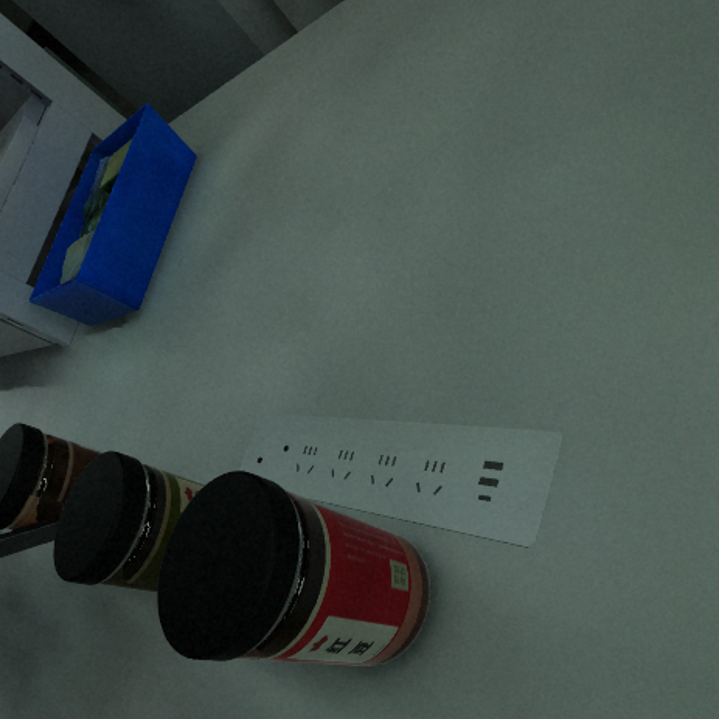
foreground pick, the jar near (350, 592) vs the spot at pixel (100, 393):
The jar near (350, 592).
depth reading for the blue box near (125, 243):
0.809 meters.
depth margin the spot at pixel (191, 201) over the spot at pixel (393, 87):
0.264 meters.
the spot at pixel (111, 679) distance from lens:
0.445 meters.
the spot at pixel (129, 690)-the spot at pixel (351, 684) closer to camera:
The spot at pixel (351, 684).
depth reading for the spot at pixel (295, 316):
0.520 meters.
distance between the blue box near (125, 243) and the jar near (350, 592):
0.699 meters.
